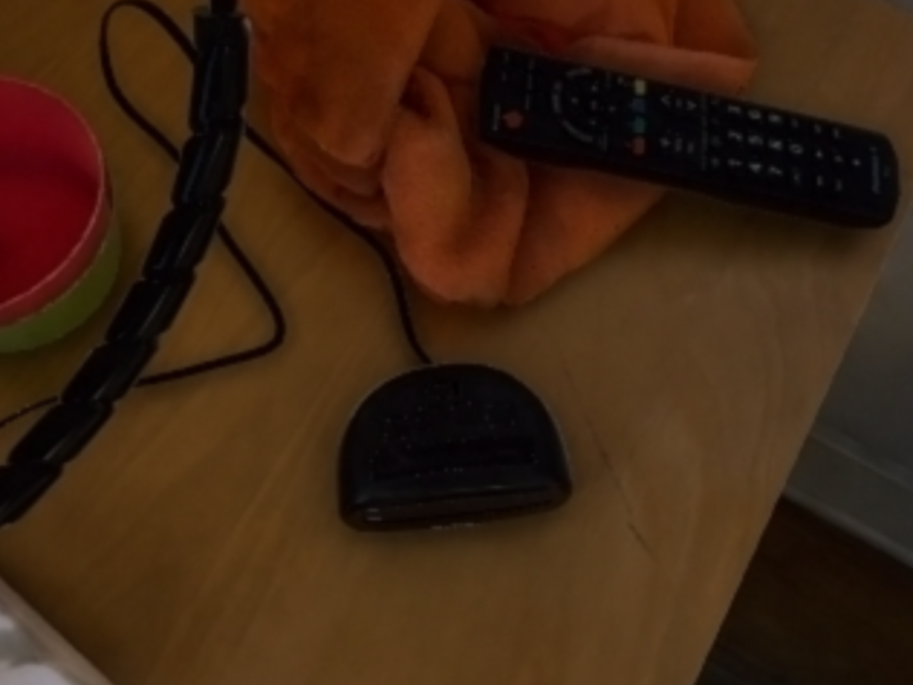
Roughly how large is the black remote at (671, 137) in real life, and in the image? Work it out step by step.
Actual size ≈ 21.2 cm
Opposite edges: (476, 94), (901, 189)
Apparent size = √((901 - 476)² + (189 - 94)²) = 435 px
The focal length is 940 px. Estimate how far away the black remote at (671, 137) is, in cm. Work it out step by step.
Distance = focal length · actual size / apparent size = 940 · 21.2 / 435 = 45.8 cm
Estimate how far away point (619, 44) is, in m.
0.441
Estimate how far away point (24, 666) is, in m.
0.355
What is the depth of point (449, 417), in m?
0.391
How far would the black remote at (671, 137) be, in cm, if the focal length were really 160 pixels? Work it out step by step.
Distance = focal length · actual size / apparent size = 160 · 21.2 / 435 = 7.8 cm
